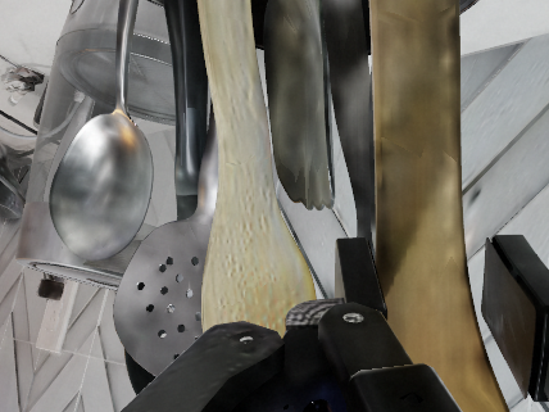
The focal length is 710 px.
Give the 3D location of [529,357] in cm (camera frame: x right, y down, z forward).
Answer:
(4.9, 2.9, 13.4)

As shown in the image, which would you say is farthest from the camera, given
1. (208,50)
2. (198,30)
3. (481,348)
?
(198,30)

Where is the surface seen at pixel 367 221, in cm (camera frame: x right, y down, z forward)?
(3.3, 0.5, 24.9)

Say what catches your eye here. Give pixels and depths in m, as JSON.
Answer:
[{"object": "metal utensil", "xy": [110, 190], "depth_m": 0.350}, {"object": "wooden spatula", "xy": [249, 286], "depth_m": 0.313}, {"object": "flat utensil", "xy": [295, 50], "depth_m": 0.292}]

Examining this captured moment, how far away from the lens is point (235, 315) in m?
0.31

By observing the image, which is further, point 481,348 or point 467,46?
point 467,46

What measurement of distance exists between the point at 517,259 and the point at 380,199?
0.116 feet

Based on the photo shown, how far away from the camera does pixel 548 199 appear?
475 mm

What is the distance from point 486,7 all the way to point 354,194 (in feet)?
1.04

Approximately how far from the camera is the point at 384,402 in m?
0.09

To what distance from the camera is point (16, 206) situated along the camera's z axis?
1.15m

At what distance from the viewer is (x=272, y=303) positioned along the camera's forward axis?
0.32m

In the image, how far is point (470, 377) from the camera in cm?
16.0

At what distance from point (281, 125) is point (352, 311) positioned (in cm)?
18.6

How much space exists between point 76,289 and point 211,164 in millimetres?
690

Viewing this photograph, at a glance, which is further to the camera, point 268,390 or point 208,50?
point 208,50

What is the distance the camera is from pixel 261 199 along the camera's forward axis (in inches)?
12.34

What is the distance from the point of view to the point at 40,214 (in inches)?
20.00
